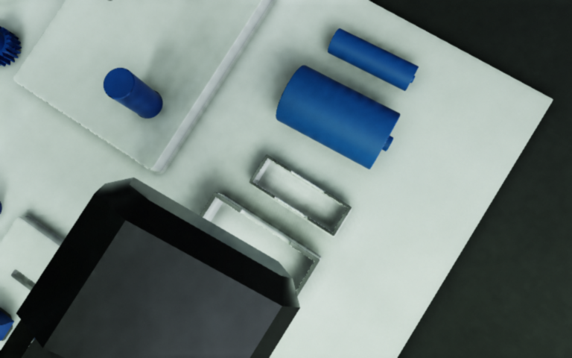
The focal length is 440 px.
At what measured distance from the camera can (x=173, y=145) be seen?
254 millimetres

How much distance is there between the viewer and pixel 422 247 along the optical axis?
0.24 metres

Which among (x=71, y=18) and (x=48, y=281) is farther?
(x=71, y=18)

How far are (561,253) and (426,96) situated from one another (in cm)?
11.2

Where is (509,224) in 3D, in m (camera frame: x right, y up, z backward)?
(0.123, -0.025, -0.243)

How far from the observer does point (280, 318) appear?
11.4cm

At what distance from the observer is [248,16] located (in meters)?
0.25

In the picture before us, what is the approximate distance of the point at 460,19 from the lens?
10.20 inches

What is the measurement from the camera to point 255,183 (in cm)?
24.0

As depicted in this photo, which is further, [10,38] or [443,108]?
[10,38]

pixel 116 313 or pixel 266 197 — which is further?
pixel 266 197

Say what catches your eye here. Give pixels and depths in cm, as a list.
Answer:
- thin blue cylinder (370, 55): 24.0 cm
- large blue cylinder (299, 110): 22.4 cm

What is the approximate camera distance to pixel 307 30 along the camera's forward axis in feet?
0.86

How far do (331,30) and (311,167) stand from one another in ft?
0.27

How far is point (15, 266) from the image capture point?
252mm

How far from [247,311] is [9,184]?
0.23 m

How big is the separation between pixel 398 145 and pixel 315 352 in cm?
12.3

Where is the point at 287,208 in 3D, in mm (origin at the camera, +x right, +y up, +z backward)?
(1, -17, -249)
